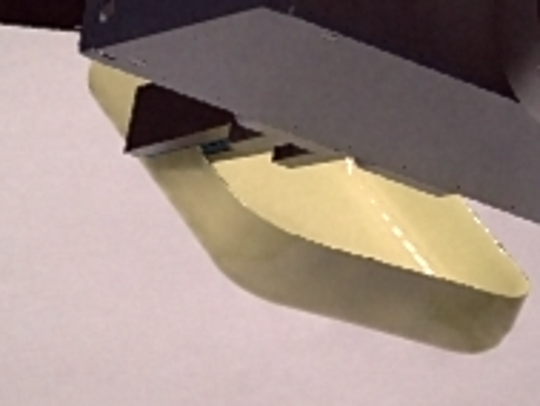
i need the depth for the point at (10, 310)

Roughly 1.5 m from the viewpoint.

Identify whichever of the point at (295, 353) and the point at (7, 32) lies farther from the camera.

The point at (7, 32) sits farther back.

Compute the depth of the point at (247, 250) in camera coordinates.

1.2 m from the camera.

Checking: how far is the point at (41, 4) from my camera right now?

The camera is 2.7 m from the point at (41, 4).

what depth is the point at (184, 12) at

1.1 m from the camera.

